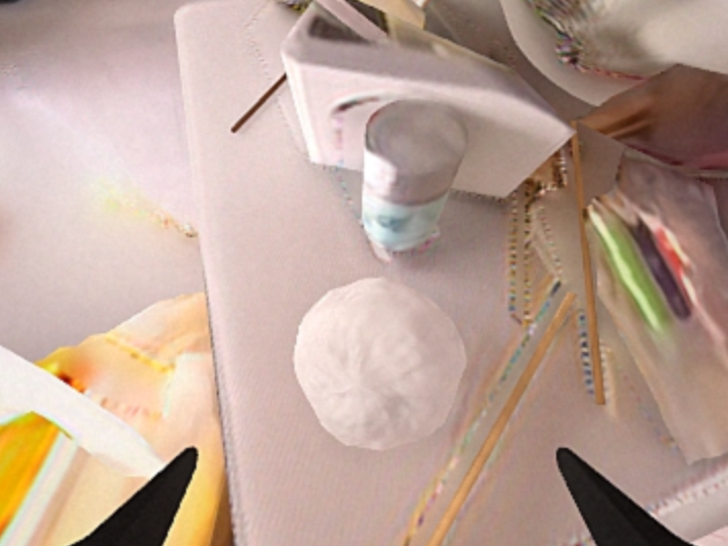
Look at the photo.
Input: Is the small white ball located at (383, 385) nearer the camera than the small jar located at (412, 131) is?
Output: Yes
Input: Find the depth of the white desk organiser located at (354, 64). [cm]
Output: ~16.4 cm
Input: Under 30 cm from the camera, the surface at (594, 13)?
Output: Yes
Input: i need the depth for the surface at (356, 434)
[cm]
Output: ~11.5 cm
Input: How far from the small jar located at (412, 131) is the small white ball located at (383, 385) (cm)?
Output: ~10.7 cm
